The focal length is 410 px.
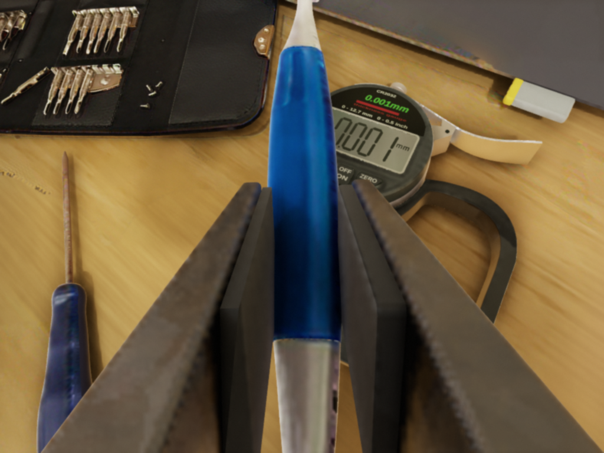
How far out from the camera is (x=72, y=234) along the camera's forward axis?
7.66 inches

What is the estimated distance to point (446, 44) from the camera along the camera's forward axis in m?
0.190

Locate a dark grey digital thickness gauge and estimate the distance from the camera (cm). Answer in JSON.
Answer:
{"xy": [373, 134], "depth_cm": 16.8}

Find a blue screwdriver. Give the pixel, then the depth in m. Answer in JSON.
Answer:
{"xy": [73, 341], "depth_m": 0.161}

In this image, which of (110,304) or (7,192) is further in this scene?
(7,192)

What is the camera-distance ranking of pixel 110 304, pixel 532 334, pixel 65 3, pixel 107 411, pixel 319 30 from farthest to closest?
pixel 65 3 → pixel 319 30 → pixel 110 304 → pixel 532 334 → pixel 107 411

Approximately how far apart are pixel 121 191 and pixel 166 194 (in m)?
0.023

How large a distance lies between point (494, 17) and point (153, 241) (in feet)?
0.623

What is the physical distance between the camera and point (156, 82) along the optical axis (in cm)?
22.2

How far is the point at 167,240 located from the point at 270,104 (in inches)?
3.37

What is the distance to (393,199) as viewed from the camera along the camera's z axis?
0.538 ft

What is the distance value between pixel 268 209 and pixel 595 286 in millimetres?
147

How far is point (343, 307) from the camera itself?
0.276 feet

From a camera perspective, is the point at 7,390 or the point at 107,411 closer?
the point at 107,411

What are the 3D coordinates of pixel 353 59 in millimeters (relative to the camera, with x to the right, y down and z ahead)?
(27, -88, 217)

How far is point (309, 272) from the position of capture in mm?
90

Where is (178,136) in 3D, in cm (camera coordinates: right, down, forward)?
(-6.3, -4.6, 21.0)

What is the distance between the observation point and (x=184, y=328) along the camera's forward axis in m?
0.039

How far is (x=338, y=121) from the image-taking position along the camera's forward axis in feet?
0.565
